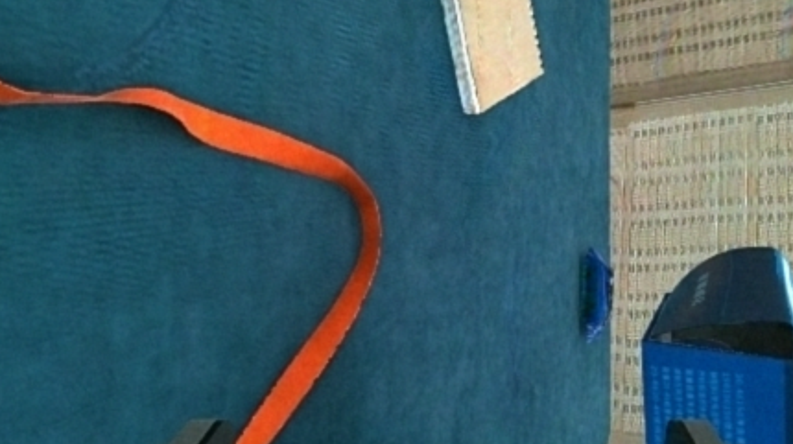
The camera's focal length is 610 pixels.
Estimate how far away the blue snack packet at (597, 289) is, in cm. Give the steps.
Actual size ≈ 9.2 cm
Endpoints: (596, 333), (599, 254)
Apparent size = √((599 - 596)² + (333 - 254)²) = 79 px
Distance from the camera = focal length · actual size / apparent size = 610 · 9.2 / 79 = 71.0 cm
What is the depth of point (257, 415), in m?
0.280
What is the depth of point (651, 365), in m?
0.229
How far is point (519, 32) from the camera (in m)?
0.531
